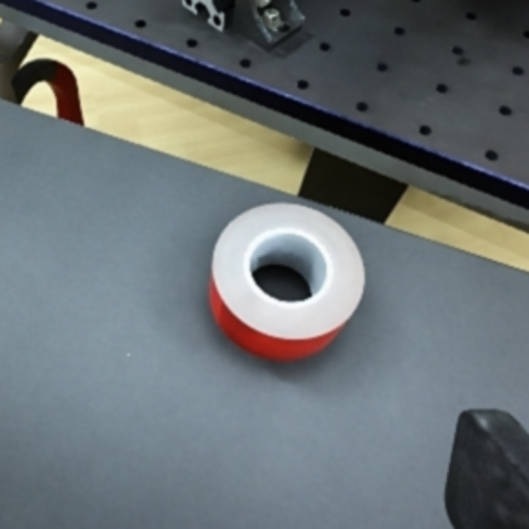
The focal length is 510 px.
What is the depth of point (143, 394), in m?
0.178
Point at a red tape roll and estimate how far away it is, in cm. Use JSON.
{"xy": [230, 289], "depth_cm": 17.0}
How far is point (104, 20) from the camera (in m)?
0.266
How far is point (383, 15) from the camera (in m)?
0.271
